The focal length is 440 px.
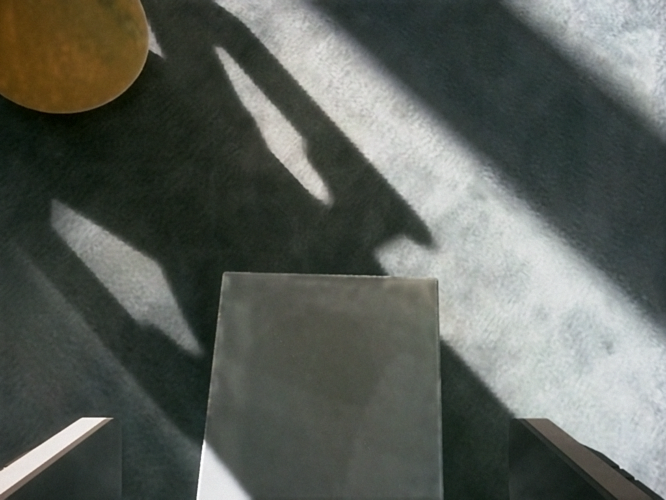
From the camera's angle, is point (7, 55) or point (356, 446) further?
point (7, 55)

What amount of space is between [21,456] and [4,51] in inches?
6.40

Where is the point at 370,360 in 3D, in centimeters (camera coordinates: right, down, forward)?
(1.1, 3.2, 12.8)

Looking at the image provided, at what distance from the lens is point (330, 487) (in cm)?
12.1

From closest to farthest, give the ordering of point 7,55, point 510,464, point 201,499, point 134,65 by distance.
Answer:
point 510,464 → point 201,499 → point 7,55 → point 134,65

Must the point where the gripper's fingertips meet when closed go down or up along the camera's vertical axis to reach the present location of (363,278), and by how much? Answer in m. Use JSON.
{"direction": "up", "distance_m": 0.038}

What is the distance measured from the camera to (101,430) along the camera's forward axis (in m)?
0.090

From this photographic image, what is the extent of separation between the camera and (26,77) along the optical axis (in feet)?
0.597

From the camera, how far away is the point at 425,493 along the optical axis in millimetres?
121

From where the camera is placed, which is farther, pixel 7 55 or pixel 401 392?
pixel 7 55

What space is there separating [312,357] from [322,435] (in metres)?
0.021

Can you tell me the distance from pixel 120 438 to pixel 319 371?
0.172ft

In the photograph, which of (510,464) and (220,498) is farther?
(220,498)

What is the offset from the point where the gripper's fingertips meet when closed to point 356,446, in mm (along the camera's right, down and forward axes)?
(10, 8, 19)

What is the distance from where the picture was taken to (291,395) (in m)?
0.126

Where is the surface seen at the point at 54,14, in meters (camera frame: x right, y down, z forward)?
(-0.105, -0.088, 0.167)

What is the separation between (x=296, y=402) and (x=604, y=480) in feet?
0.255

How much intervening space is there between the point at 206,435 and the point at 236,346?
25mm

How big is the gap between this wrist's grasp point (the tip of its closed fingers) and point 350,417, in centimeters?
2.3

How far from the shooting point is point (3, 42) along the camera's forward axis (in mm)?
172

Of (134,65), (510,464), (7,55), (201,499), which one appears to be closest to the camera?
(510,464)

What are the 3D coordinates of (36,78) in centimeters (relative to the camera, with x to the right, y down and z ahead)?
(-12.2, -7.0, 18.2)

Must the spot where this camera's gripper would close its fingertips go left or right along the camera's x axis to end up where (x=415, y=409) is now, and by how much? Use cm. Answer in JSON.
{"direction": "right", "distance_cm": 2.7}

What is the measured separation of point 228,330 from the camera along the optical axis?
130mm

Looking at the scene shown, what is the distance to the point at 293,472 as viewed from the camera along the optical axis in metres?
0.121

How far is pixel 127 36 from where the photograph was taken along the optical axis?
0.189 meters
